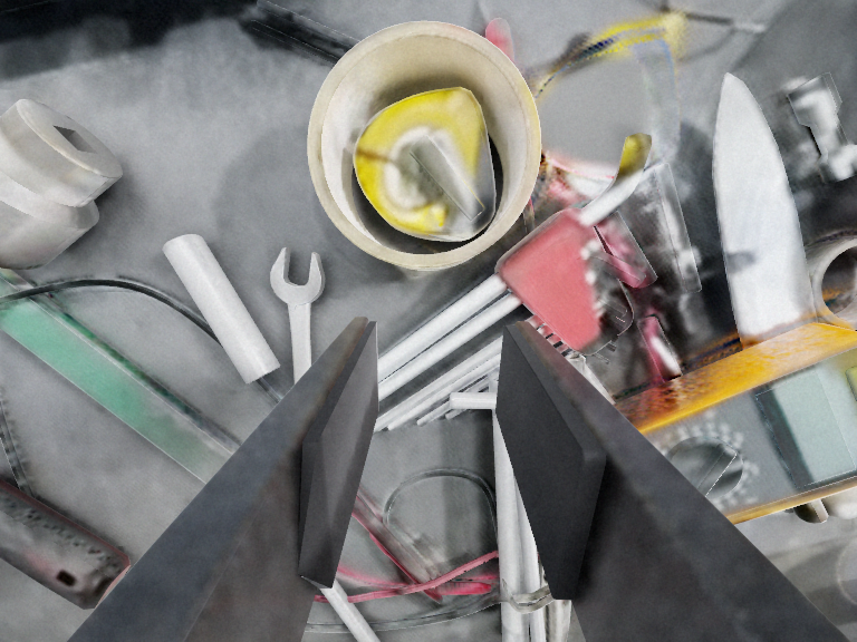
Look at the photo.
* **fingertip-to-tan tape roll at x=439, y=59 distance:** 127 mm.
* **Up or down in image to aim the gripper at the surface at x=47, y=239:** Up.
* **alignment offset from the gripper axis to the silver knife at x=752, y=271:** 154 mm right, then 14 mm up.
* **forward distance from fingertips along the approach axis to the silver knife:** 78 mm.
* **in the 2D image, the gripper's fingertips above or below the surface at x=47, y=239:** Below.
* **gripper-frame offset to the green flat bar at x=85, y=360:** 193 mm left, then 36 mm down, then 79 mm forward.
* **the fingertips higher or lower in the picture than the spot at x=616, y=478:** Higher.
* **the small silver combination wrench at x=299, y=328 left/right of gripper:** Left.
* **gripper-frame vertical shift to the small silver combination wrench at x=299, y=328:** 18 mm down.
